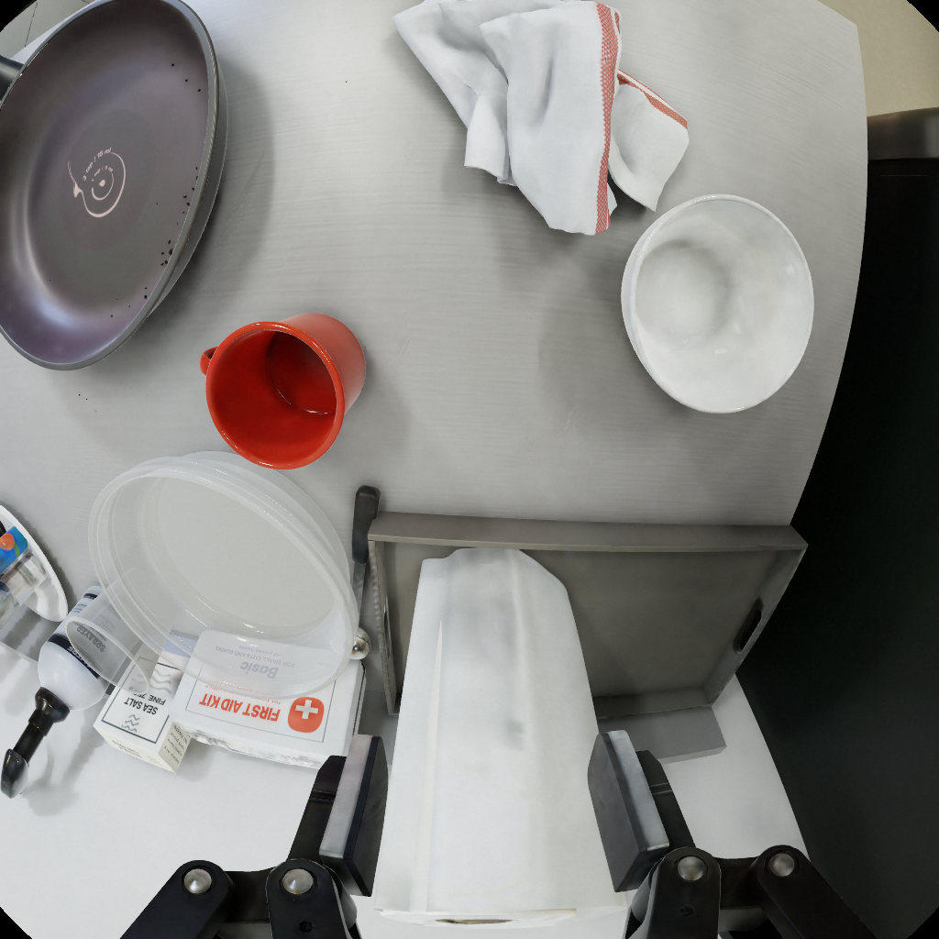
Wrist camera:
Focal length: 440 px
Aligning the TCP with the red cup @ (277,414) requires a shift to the left.
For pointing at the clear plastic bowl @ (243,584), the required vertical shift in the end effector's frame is down.
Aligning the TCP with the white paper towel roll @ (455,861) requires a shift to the left.
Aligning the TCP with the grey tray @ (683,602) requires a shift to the right.
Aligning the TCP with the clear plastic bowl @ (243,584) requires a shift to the left.
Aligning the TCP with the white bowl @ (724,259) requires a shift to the right.
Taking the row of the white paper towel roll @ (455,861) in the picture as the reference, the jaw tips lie above it.
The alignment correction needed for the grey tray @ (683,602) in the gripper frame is 21.6 cm to the right and 13.2 cm down.
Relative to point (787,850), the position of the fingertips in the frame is higher.
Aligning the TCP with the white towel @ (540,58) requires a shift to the right.
